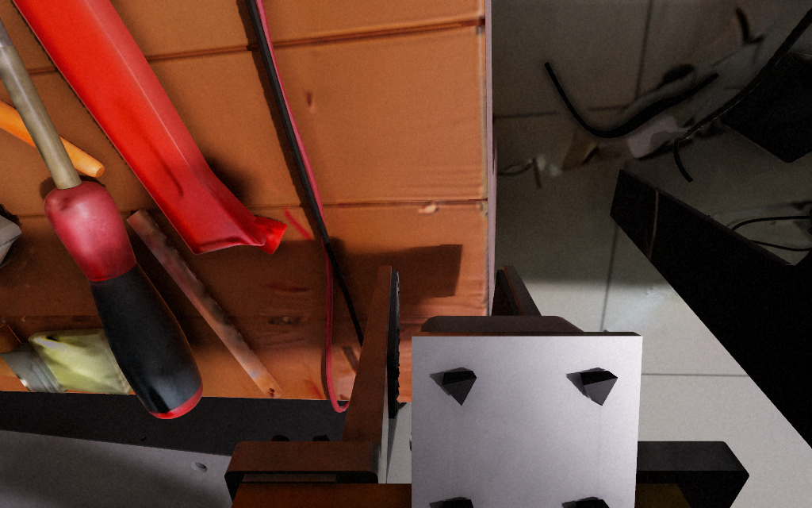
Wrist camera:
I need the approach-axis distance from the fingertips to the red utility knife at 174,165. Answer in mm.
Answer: 24 mm.
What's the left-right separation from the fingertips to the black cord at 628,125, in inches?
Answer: Right 8.8 in.
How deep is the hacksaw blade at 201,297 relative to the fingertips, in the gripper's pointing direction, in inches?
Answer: 1.6 in.
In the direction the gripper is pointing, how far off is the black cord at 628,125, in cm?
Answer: 34.4 cm.
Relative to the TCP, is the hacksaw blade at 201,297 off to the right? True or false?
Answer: False.
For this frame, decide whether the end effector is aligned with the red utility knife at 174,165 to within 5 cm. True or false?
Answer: False.
